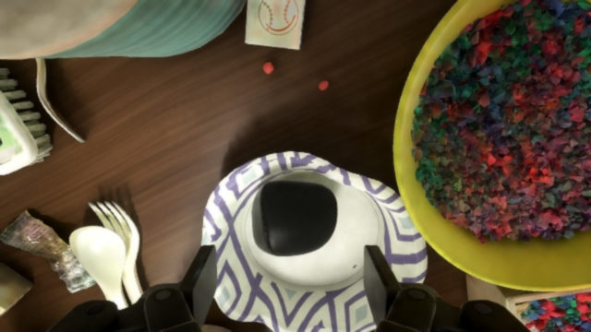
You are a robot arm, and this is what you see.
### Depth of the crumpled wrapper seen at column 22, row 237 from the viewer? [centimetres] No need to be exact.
26

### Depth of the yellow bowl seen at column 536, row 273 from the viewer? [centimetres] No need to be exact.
20

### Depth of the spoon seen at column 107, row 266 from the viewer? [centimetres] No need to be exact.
27

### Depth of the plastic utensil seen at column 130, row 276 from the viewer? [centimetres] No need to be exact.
27

